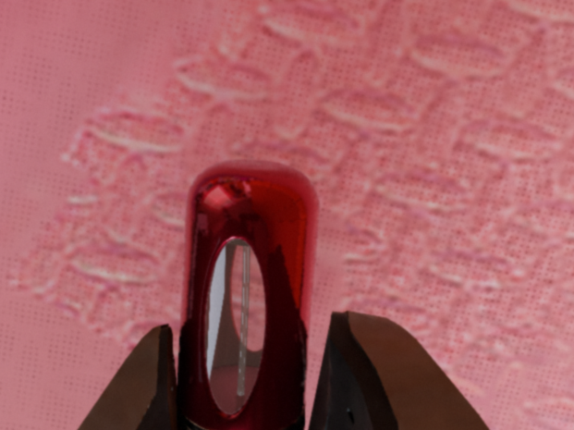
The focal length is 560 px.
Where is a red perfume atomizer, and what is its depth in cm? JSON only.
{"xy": [253, 211], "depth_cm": 9.3}
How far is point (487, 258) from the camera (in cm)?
18.4
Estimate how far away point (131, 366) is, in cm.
9.4
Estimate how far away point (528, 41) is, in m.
0.173
